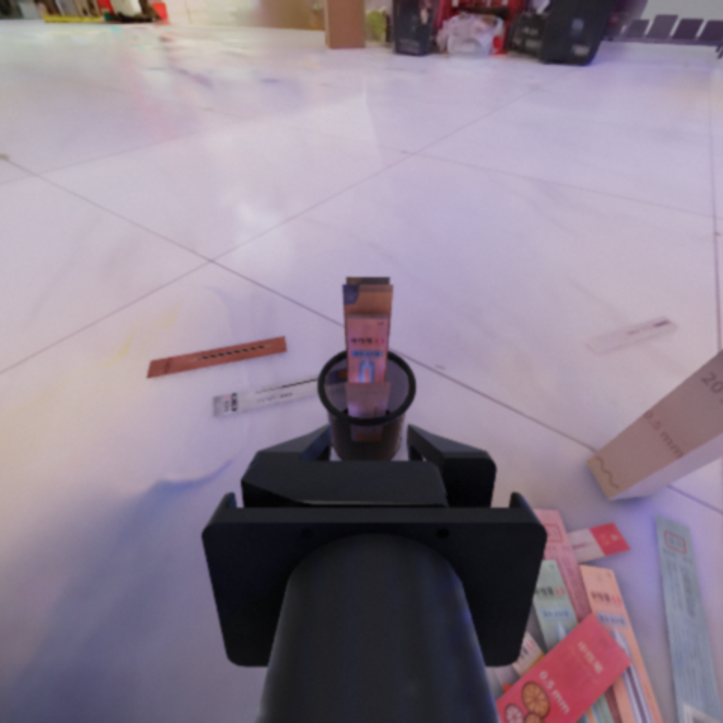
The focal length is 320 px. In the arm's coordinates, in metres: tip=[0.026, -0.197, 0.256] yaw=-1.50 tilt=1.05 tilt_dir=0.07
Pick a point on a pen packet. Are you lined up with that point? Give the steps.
Pen packet: pixel (360, 404)
Spot straight below the gripper: (367, 512)
Error right in the picture ≈ -0.006 m
Error up in the picture ≈ 0.045 m
Picture right, in the arm's axes = (cos(yaw), sin(yaw)) = (cos(-1.50), sin(-1.50)) = (0.071, -0.997)
Picture up, in the arm's axes = (-sin(yaw), cos(yaw)) = (0.997, 0.071)
Move = error right · picture right + error up · picture up = -0.006 · (0.071, -0.997) + 0.045 · (0.997, 0.071) = (0.044, 0.009) m
Goal = tip + move = (0.026, -0.197) + (0.044, 0.009) = (0.070, -0.188) m
Length of the move = √(0.044² + 0.009²) = 0.045 m
Lined up (within 0.02 m)? 0.045 ≥ 0.02, so no
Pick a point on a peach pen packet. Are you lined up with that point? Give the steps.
Peach pen packet: pixel (601, 594)
Spot straight below the gripper: (367, 512)
Error right in the picture ≈ 0.195 m
Error up in the picture ≈ -0.066 m
Picture right, in the arm's axes = (cos(yaw), sin(yaw)) = (cos(-1.50), sin(-1.50)) = (0.071, -0.997)
Picture up, in the arm's axes = (-sin(yaw), cos(yaw)) = (0.997, 0.071)
Move = error right · picture right + error up · picture up = 0.195 · (0.071, -0.997) + (-0.066) · (0.997, 0.071) = (-0.052, -0.199) m
Goal = tip + move = (0.026, -0.197) + (-0.052, -0.199) = (-0.026, -0.396) m
Length of the move = √((-0.052)² + (-0.199)²) = 0.206 m
Lined up (within 0.02 m)? 0.206 ≥ 0.02, so no
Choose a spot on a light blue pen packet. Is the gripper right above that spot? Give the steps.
Light blue pen packet: pixel (681, 613)
Spot straight below the gripper: (367, 512)
Error right in the picture ≈ 0.258 m
Error up in the picture ≈ -0.078 m
Picture right, in the arm's axes = (cos(yaw), sin(yaw)) = (cos(-1.50), sin(-1.50)) = (0.071, -0.997)
Picture up, in the arm's axes = (-sin(yaw), cos(yaw)) = (0.997, 0.071)
Move = error right · picture right + error up · picture up = 0.258 · (0.071, -0.997) + (-0.078) · (0.997, 0.071) = (-0.059, -0.263) m
Goal = tip + move = (0.026, -0.197) + (-0.059, -0.263) = (-0.033, -0.460) m
Length of the move = √((-0.059)² + (-0.263)²) = 0.270 m
Lined up (within 0.02 m)? 0.270 ≥ 0.02, so no
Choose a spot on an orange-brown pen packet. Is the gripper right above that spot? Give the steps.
Orange-brown pen packet: pixel (155, 369)
Spot straight below the gripper: (367, 512)
Error right in the picture ≈ -0.286 m
Error up in the picture ≈ 0.181 m
Picture right, in the arm's axes = (cos(yaw), sin(yaw)) = (cos(-1.50), sin(-1.50)) = (0.071, -0.997)
Picture up, in the arm's axes = (-sin(yaw), cos(yaw)) = (0.997, 0.071)
Move = error right · picture right + error up · picture up = -0.286 · (0.071, -0.997) + 0.181 · (0.997, 0.071) = (0.160, 0.298) m
Goal = tip + move = (0.026, -0.197) + (0.160, 0.298) = (0.186, 0.101) m
Length of the move = √(0.160² + 0.298²) = 0.338 m
Lined up (within 0.02 m)? 0.338 ≥ 0.02, so no
